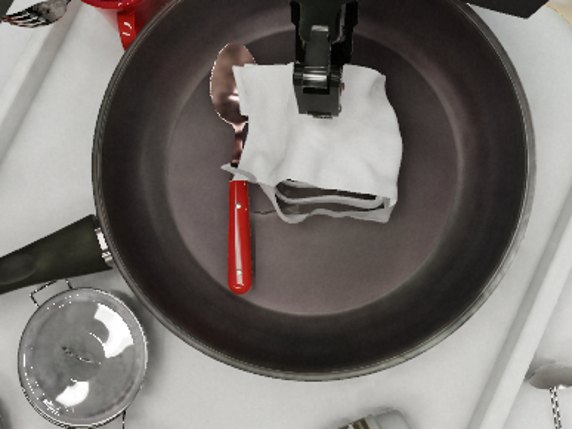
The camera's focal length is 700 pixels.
[request] What's the z-distance of the round lidded container at (65,364) from the camera in cm? A rough figure will do. Answer in a sentence.
[reply] Measured from the camera, the round lidded container at (65,364) is 51 cm away.
[request] Along the viewing direction, how far away is the spot at (53,382) in cm? A rough figure will do. Answer in a sentence.
[reply] The camera is separated from the spot at (53,382) by 51 cm.
[request] Not the pixel distance, the real one: how far is the spot at (33,394) from the round lidded container at (65,364) in cm? A rough figure will do. Answer in a sentence.
[reply] The spot at (33,394) and the round lidded container at (65,364) sit about 3 cm from each other.
[request] What depth does the camera see the spot at (451,156) at in cm? A rough figure will do. Answer in a sentence.
[reply] The distance between the lens and the spot at (451,156) is 54 cm.
[request] How much distance separates the camera from the spot at (439,70) in cm? A rough figure will do. Answer in a sentence.
[reply] The spot at (439,70) is at a depth of 54 cm.
